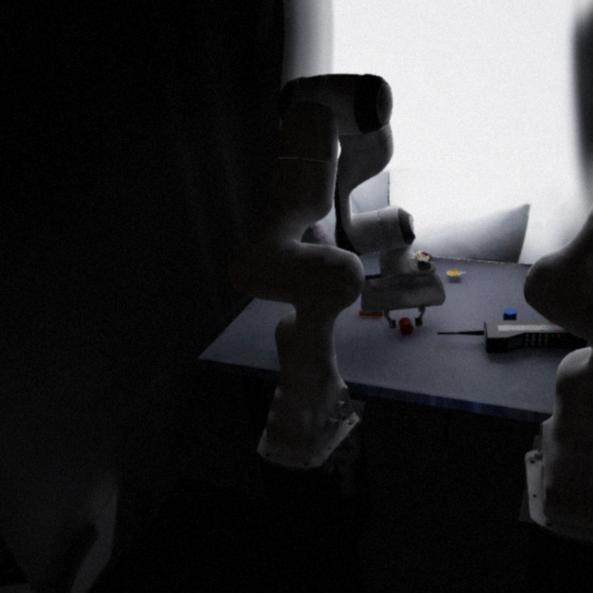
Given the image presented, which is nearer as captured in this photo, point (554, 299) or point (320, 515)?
point (554, 299)

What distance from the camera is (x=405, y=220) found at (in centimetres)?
143.9

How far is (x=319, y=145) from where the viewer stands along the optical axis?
1061 millimetres

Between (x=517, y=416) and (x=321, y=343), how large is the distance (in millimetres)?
435

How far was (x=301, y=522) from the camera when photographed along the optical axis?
1388 mm

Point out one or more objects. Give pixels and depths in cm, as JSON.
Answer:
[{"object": "black handheld electronics", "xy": [501, 333], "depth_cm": 139.5}]

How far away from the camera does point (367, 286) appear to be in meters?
1.521

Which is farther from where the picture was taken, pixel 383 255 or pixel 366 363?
pixel 383 255

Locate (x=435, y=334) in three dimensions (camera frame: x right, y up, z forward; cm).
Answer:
(32.9, -9.1, 149.2)

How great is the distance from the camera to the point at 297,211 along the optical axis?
3.512 feet

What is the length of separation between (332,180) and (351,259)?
0.146 metres

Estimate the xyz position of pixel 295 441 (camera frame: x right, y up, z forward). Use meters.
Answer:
(-0.003, -0.268, 1.168)

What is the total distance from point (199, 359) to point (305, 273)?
0.575 metres

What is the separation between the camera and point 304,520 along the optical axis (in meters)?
1.380

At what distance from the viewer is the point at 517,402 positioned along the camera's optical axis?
1258 millimetres

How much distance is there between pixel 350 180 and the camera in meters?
1.339

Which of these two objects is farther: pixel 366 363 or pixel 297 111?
pixel 366 363

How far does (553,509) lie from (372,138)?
740mm
